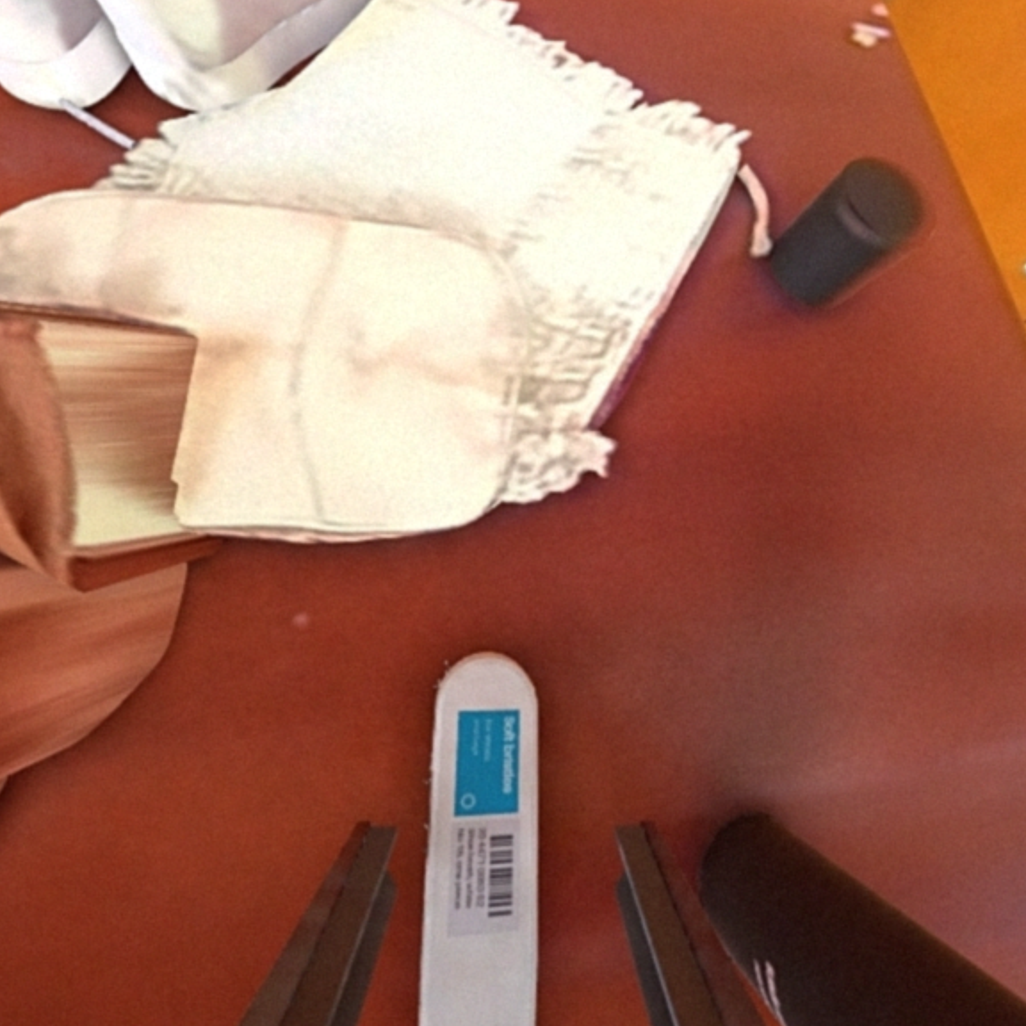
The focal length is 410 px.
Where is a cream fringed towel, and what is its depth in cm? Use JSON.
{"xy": [499, 127], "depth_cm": 19.6}
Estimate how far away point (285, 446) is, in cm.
14.5
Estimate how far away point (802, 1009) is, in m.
0.114
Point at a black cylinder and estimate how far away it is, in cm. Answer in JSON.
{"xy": [864, 241], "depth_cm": 19.5}
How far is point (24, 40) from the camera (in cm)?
16.9
